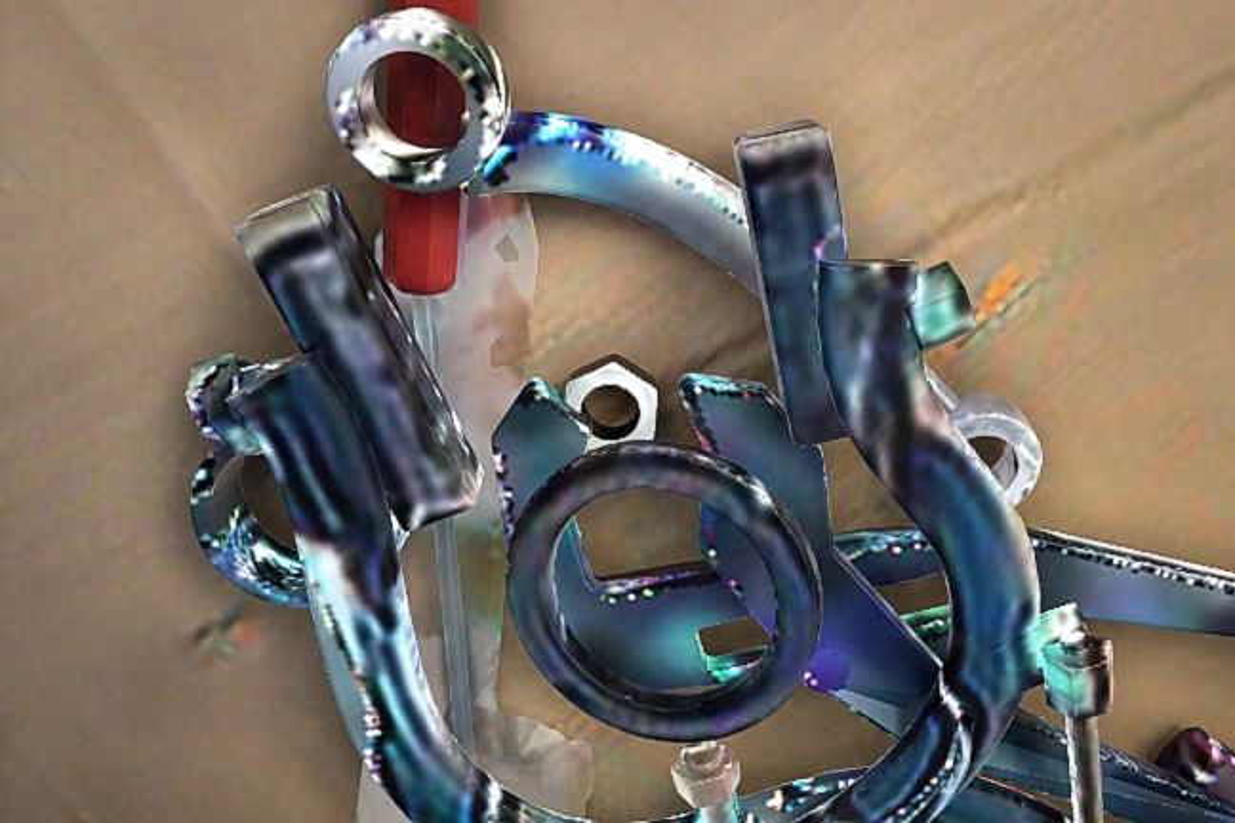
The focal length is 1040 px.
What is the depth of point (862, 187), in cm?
15.8
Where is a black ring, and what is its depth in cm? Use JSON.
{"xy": [605, 467], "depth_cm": 14.4}
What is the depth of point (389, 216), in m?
0.145
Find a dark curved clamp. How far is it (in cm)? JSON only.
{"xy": [862, 380], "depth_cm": 13.8}
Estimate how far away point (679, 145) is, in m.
0.155
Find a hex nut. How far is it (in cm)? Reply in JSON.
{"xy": [639, 378], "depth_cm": 15.9}
